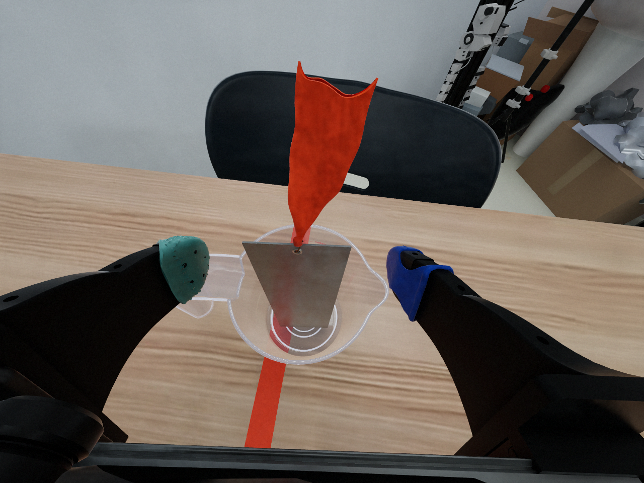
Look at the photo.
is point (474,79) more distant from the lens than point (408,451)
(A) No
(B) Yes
B
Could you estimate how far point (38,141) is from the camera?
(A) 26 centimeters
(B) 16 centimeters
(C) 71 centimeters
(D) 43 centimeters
C
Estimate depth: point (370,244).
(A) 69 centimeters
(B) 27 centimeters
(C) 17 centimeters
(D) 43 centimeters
B
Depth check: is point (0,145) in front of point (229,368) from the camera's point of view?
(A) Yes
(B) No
B
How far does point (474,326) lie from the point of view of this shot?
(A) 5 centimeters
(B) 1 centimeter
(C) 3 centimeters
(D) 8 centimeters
D
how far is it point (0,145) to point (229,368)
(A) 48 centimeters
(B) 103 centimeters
B
